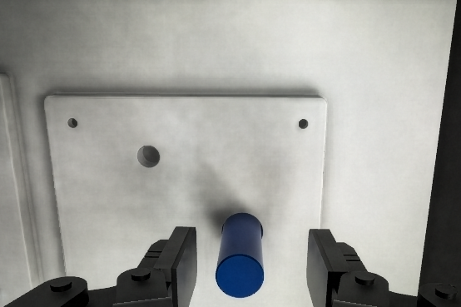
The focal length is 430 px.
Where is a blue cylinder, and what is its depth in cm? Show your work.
Position in the image: (237, 236)
Edges: (219, 255), (262, 255)
Size in the image = 262 - 219 = 43 px
Physical size ~ 1.5 cm
Distance from the camera = focal length * physical size / size in the image = 430 * 1.5 / 43 = 15.0 cm
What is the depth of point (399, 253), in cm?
19.2
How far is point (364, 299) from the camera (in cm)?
10.2
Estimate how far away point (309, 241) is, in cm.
15.1
